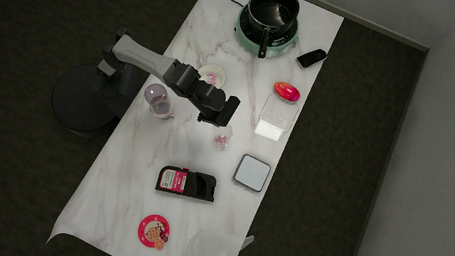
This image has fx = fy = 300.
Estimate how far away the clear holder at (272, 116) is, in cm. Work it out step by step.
Real span ~ 13.1 cm
Edge pixels: (260, 111), (291, 125)
Span in pixels = sqrt((291 - 260)**2 + (125 - 111)**2) = 34 px
Depth = focal length * real span / span in pixels = 300 * 13.1 / 34 = 115.6 cm
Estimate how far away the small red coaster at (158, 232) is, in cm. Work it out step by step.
Real span ~ 11.5 cm
Edge pixels: (138, 226), (168, 235)
Span in pixels = sqrt((168 - 138)**2 + (235 - 226)**2) = 31 px
Depth = focal length * real span / span in pixels = 300 * 11.5 / 31 = 111.3 cm
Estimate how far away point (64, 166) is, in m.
1.853
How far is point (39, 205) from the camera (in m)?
1.781
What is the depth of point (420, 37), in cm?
210.8
